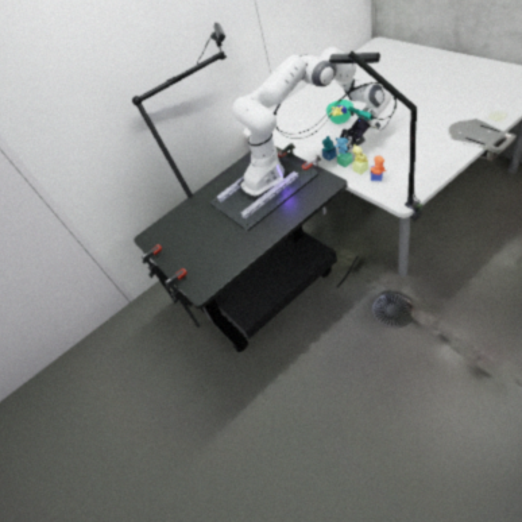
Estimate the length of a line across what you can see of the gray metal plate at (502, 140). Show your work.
True size ≈ 28.1 cm
Edges: (450, 126), (505, 149)
Size in pixels = √((505 − 450)² + (149 − 126)²) = 60 px
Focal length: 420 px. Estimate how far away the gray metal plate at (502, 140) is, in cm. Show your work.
Distance = focal length × true size / size in pixels = 420 × 28.1 / 60 = 196.7 cm
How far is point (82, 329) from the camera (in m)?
2.69
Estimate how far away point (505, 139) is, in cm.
194.7
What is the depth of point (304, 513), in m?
1.77
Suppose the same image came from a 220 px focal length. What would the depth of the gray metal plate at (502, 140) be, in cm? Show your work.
Distance = focal length × true size / size in pixels = 220 × 28.1 / 60 = 103.0 cm
